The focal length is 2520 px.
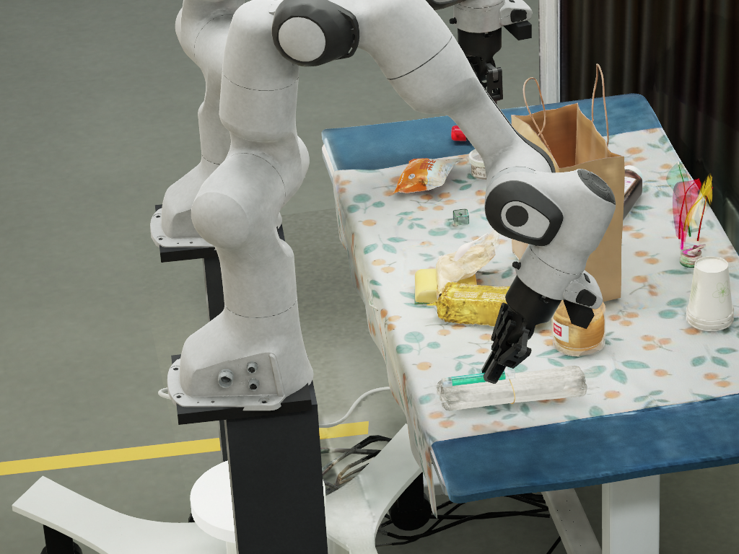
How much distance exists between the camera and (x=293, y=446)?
385.7 centimetres

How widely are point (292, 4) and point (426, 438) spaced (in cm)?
71.0

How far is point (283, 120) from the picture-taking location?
3.597m

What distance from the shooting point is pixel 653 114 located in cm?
460.5

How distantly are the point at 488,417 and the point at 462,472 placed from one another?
149mm

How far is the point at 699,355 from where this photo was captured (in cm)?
388.6

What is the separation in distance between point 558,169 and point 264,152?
0.500 m

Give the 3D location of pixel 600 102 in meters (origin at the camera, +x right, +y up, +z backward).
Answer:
(0.428, 0.324, -4.659)

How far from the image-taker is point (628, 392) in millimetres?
3804

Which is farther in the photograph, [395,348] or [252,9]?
[395,348]

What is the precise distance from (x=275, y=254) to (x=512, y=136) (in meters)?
0.390

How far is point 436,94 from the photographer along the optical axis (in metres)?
3.482

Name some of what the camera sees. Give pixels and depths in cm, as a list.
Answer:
- white paper cups (702, 301): 392.8 cm
- multicoloured feathers (689, 192): 405.1 cm
- straws (524, 383): 376.9 cm
- gold snack packet (478, 307): 397.5 cm

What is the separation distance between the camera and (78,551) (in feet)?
15.202

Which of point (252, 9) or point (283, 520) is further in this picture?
point (283, 520)

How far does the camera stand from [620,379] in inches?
150.91

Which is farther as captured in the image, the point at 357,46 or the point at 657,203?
the point at 657,203

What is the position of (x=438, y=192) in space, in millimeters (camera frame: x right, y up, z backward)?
(120, 146, -4382)
